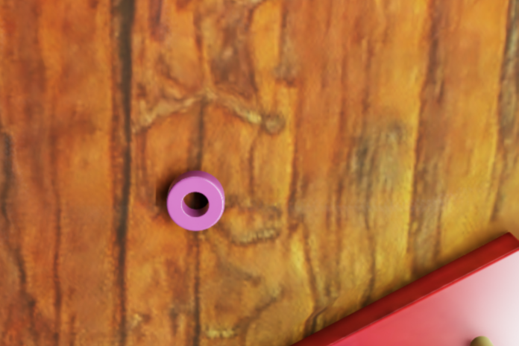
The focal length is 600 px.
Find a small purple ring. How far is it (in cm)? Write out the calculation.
Location: (203, 221)
Edge pixels: (195, 170), (195, 231)
Size in pixels = 231 - 170 = 61 px
Actual size ~ 2.1 cm
Distance = focal length * actual size / size in pixels = 600 * 2.1 / 61 = 20.7 cm
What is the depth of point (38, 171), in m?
0.213
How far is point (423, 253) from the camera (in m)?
0.225
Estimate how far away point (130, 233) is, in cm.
22.1
